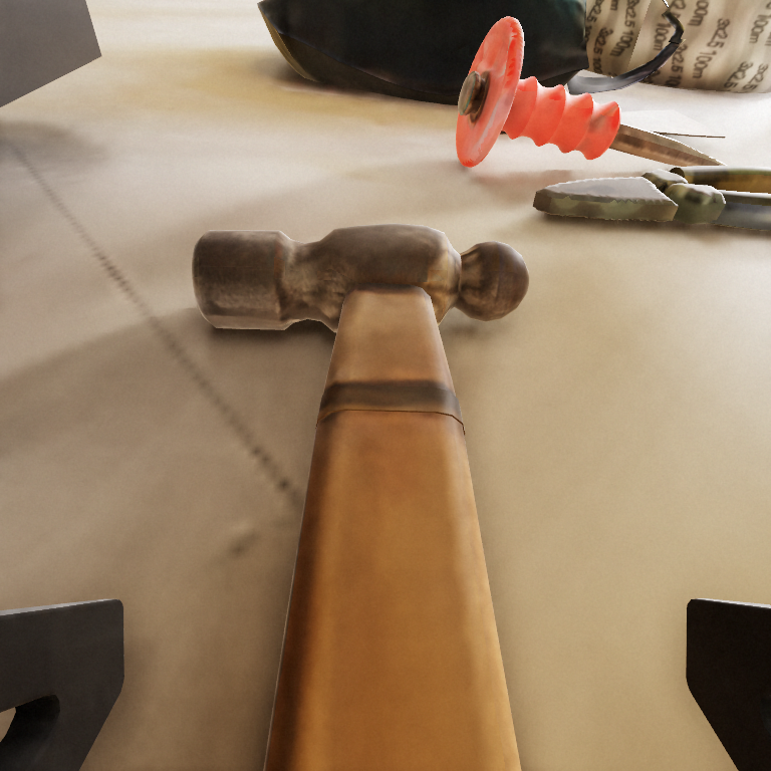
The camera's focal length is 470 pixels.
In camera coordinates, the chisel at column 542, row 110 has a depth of 28.3 centimetres.
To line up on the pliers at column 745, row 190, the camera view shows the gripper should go up.
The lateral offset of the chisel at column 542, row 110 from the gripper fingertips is 9.2 centimetres to the right.
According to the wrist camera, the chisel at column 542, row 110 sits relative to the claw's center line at 20.3 centimetres up.
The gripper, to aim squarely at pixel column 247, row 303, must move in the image up.
